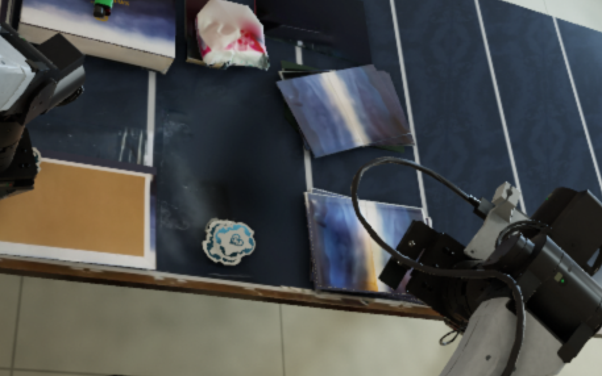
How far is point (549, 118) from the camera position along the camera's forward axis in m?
1.587

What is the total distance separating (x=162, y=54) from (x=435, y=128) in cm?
51.0

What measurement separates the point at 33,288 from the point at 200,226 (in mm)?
683

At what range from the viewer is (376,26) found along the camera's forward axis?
58.56 inches

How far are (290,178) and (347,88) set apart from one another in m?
0.215

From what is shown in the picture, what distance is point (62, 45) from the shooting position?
2.811ft

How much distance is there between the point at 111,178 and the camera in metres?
1.099

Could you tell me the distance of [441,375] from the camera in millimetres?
584

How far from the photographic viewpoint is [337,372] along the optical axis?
1.879 m

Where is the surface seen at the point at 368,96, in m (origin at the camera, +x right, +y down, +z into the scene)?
(0.112, -0.153, 1.373)

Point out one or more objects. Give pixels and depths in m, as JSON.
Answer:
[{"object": "tan board", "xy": [67, 228], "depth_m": 1.038}, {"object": "dark rectangular slab", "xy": [304, 21], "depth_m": 1.403}, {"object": "crumpled packet", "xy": [232, 44], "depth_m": 1.235}, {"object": "blue printed card", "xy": [341, 104], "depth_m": 1.337}]

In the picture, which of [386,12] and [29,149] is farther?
[386,12]

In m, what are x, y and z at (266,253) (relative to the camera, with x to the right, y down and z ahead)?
(-0.048, 0.091, 1.155)

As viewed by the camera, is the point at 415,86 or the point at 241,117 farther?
the point at 415,86

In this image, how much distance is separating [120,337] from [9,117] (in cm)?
96.4

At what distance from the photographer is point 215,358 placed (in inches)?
69.41

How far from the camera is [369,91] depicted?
1.380 metres

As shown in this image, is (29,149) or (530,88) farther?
(530,88)
